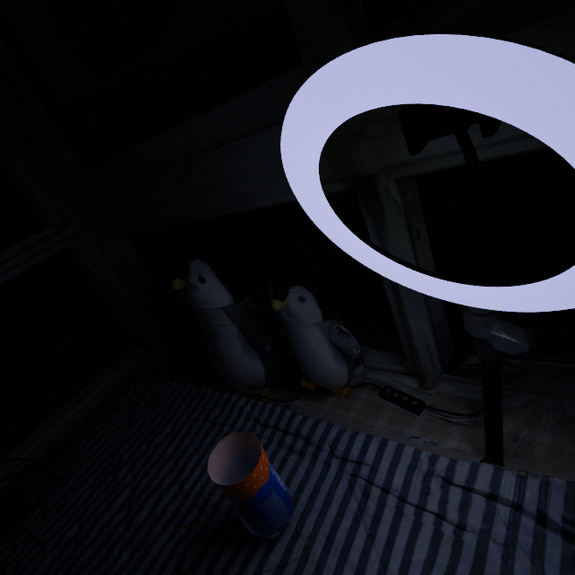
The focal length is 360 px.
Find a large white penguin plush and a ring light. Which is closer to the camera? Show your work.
Large white penguin plush: pixel (240, 341), depth ≈ 63.4 cm
Ring light: pixel (468, 83), depth ≈ 16.5 cm
Compare the depths: 16.5 < 63.4
Closer: ring light
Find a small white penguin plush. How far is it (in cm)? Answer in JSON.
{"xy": [314, 338], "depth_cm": 55.3}
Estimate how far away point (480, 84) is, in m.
0.162
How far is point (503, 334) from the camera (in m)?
0.329
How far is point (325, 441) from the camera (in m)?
0.515
